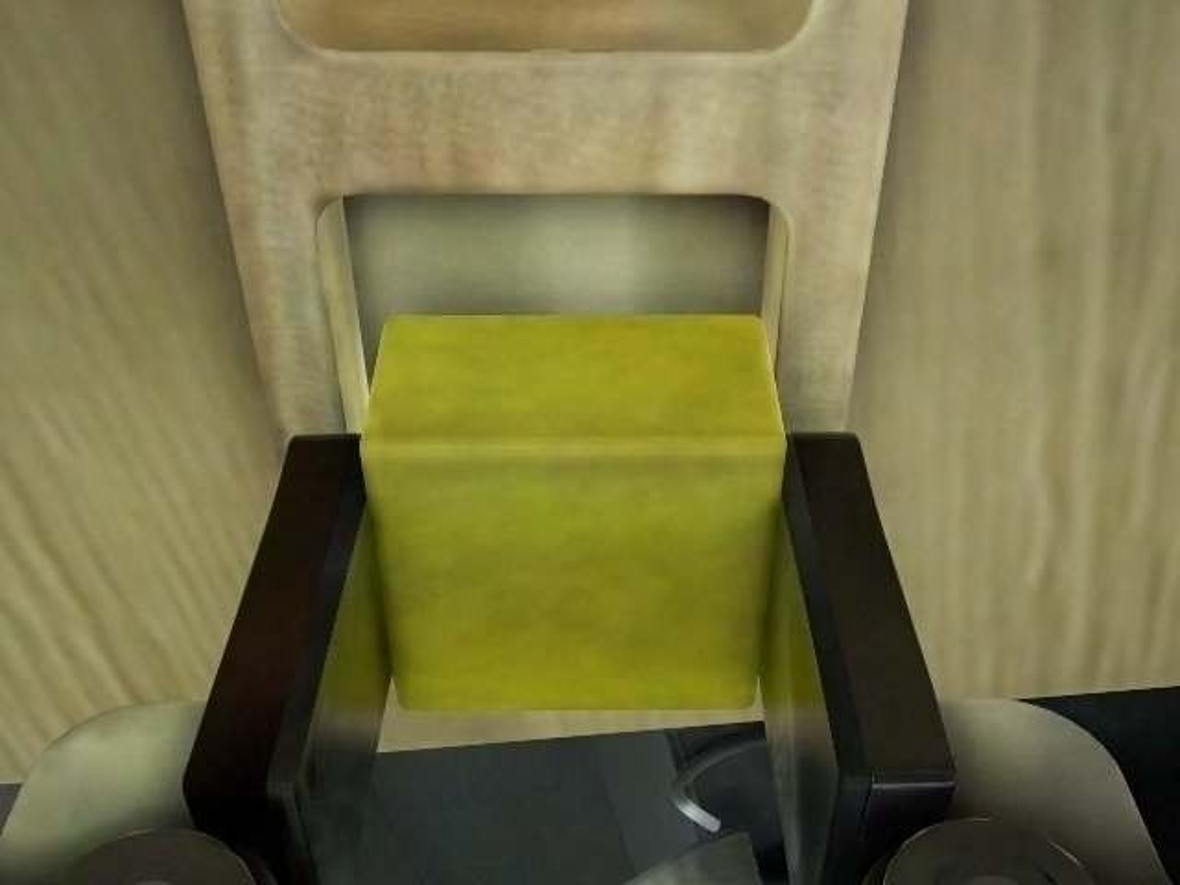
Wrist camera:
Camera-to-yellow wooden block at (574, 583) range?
roughly 10.4 cm

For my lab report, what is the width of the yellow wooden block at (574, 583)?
roughly 3.1 cm

